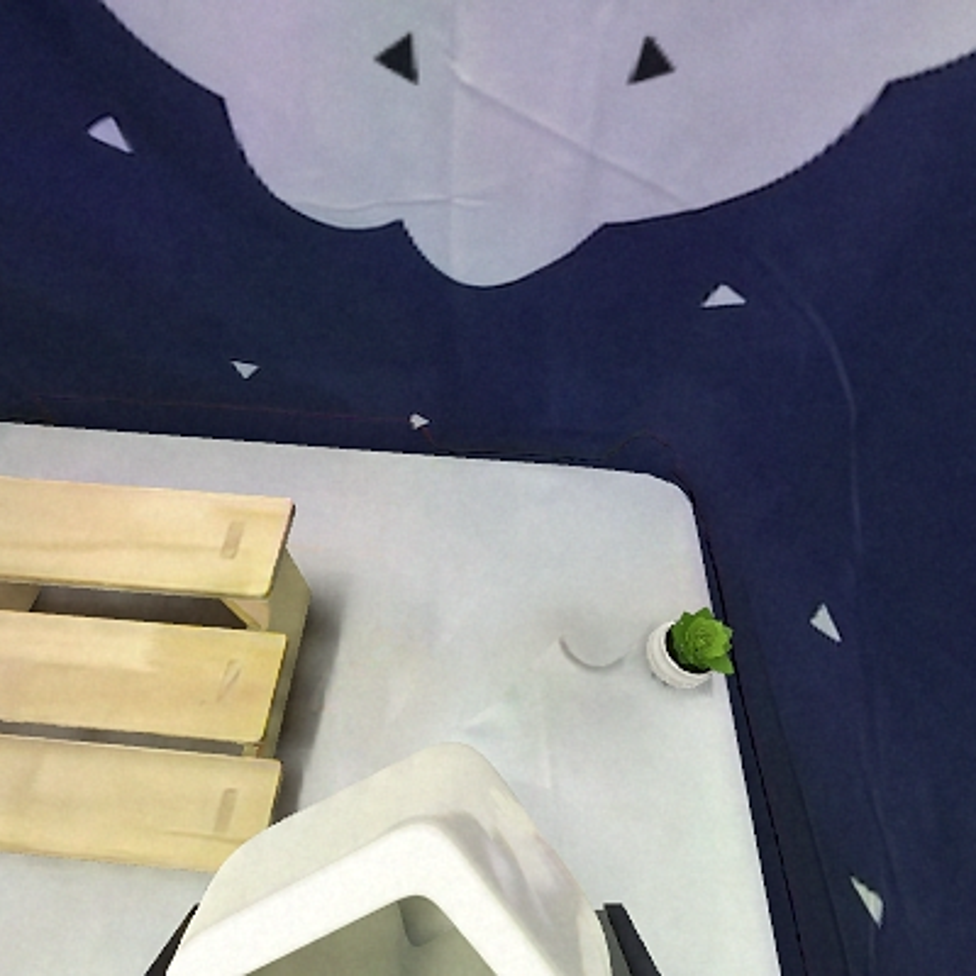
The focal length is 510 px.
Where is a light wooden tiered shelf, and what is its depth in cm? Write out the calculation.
Pixel: (228, 550)
Edges: (15, 853), (43, 481)
Size in pixels = sqrt((43 - 15)^2 + (853 - 481)^2) = 373 px
Physical size ≈ 23.7 cm
Depth = focal length * physical size / size in pixels = 510 * 23.7 / 373 = 32.4 cm
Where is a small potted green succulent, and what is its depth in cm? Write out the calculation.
Pixel: (691, 635)
Edges: (649, 663), (731, 634)
Size in pixels = sqrt((731 - 649)^2 + (663 - 634)^2) = 87 px
Physical size ≈ 7.0 cm
Depth = focal length * physical size / size in pixels = 510 * 7.0 / 87 = 41.0 cm
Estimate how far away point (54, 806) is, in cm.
33.5
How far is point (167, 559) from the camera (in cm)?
30.4
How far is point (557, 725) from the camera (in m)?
0.415
